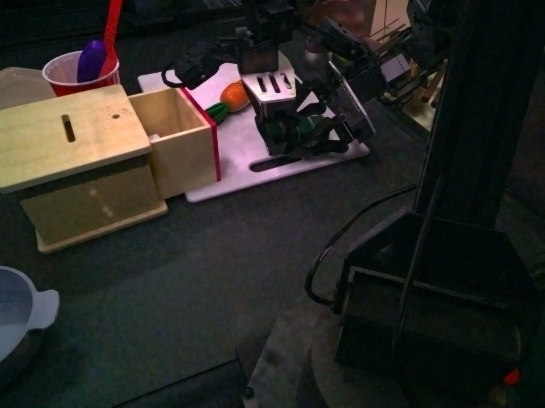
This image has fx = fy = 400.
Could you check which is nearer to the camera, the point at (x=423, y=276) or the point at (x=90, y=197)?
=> the point at (x=423, y=276)
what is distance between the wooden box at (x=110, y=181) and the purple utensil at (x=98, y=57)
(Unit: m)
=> 0.171 meters
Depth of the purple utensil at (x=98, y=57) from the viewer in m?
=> 0.496 meters
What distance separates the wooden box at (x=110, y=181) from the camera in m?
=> 0.442 meters
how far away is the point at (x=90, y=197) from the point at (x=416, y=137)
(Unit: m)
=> 0.479 meters
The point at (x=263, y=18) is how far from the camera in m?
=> 0.430 meters
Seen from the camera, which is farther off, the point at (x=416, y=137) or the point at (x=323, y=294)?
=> the point at (x=416, y=137)
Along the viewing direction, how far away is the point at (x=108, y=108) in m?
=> 0.477 meters
